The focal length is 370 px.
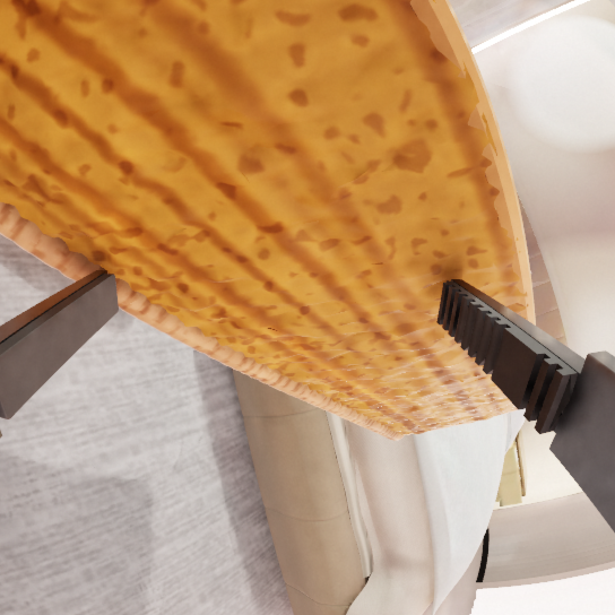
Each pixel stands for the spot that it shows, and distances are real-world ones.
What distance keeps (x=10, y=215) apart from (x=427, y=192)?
10.5 cm

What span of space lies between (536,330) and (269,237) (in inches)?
2.55

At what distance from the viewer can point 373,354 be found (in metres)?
0.149

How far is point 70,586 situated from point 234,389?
0.569 metres

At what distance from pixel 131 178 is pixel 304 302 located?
63mm

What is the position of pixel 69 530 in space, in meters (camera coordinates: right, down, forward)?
(-0.373, 0.386, 0.442)

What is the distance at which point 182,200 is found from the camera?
76 millimetres

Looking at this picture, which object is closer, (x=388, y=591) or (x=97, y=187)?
(x=97, y=187)

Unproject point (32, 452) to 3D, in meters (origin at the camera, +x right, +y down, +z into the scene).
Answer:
(-0.423, 0.247, 0.438)

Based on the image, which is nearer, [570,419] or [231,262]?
[570,419]

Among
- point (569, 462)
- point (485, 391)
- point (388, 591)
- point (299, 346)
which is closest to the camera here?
point (569, 462)

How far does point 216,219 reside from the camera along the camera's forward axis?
0.267 feet

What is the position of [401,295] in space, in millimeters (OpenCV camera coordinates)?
(29, -3, 111)

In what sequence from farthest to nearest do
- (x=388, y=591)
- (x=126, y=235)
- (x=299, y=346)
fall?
1. (x=388, y=591)
2. (x=299, y=346)
3. (x=126, y=235)

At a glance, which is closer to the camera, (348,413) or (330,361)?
(330,361)

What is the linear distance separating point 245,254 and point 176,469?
0.701 metres

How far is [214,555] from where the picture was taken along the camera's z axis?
653mm

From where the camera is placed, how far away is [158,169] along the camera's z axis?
0.068 m

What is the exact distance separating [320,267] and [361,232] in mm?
17

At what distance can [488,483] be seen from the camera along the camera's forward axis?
769 mm

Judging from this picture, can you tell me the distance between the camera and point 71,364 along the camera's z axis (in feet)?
1.779

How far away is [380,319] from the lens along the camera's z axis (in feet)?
0.404

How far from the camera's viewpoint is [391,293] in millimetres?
109
